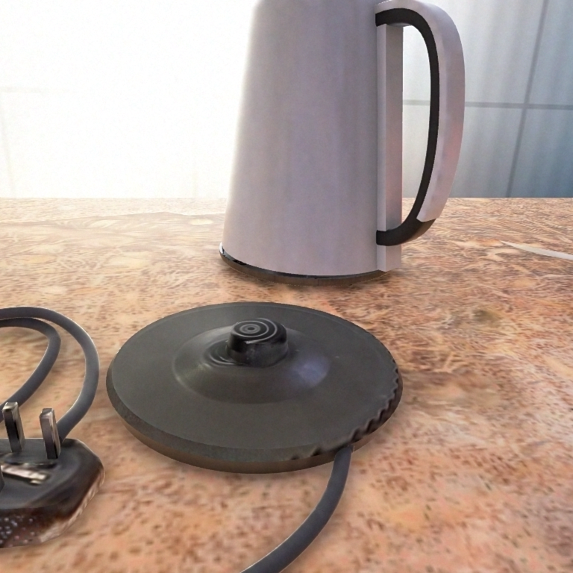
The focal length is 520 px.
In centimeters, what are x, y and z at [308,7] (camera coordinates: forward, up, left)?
(36.1, 19.2, -1.5)

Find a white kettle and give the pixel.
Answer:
(327, 134)

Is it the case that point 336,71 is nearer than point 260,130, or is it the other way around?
point 336,71

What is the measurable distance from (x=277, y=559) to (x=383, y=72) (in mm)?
325

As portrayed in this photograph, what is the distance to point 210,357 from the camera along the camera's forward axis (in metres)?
0.277

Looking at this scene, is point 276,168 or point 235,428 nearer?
point 235,428

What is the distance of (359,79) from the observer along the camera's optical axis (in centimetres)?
37.5

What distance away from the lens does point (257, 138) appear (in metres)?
0.399

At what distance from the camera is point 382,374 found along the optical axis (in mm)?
275

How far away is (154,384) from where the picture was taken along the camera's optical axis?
0.259 metres

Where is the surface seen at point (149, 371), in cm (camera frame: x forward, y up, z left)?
(27.0, -4.4, 7.1)

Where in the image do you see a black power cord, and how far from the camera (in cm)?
(66, 481), 19.7 cm

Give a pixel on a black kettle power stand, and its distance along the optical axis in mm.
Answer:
(237, 362), 272 mm

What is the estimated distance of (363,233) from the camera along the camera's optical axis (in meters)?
0.408

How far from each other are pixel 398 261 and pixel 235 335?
0.200 m

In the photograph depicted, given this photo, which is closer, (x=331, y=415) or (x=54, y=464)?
(x=54, y=464)

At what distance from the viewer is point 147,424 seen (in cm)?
23.0

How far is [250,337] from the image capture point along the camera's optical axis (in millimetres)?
270

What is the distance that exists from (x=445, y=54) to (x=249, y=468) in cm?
28.3

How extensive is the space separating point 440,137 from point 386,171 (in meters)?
0.052
